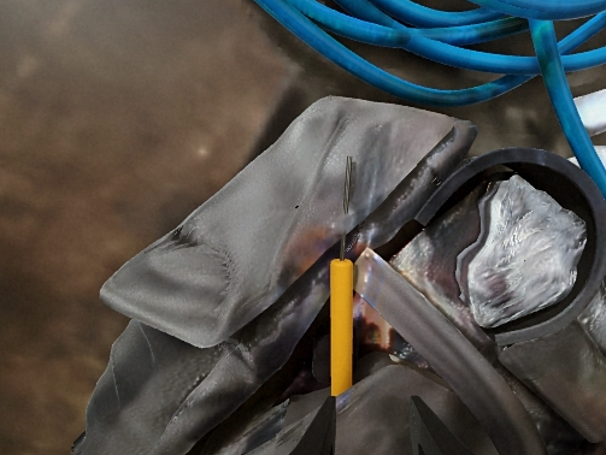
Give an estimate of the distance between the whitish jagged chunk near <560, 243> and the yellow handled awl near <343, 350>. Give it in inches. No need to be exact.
5 inches.
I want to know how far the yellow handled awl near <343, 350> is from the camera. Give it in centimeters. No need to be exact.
14 centimeters.
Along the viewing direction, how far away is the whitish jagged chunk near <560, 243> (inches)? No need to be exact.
5 inches.
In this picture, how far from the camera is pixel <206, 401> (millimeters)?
152 millimeters.
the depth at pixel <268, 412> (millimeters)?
186 millimeters.
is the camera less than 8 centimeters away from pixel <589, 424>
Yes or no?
No.
